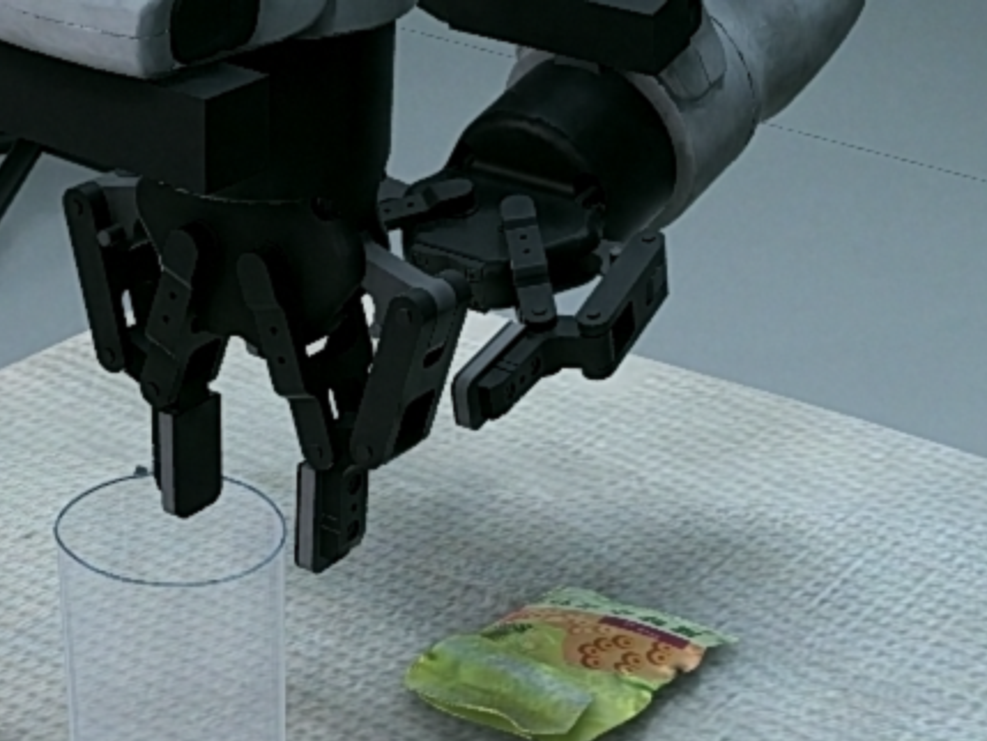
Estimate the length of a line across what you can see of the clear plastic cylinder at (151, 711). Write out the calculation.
True span ≈ 7.1 cm
Edges: (69, 713), (284, 710)
Span in the image = √((284 − 69)² + (713 − 710)²) = 215 px
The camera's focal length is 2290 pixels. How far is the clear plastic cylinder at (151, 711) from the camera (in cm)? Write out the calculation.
Distance = focal length × true span ÷ span in the image = 2290 × 7.1 ÷ 215 = 75.6 cm
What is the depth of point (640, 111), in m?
0.857
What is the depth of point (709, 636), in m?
0.956
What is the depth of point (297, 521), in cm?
69.3
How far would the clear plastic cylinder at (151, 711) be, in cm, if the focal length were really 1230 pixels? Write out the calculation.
Distance = focal length × true span ÷ span in the image = 1230 × 7.1 ÷ 215 = 40.6 cm
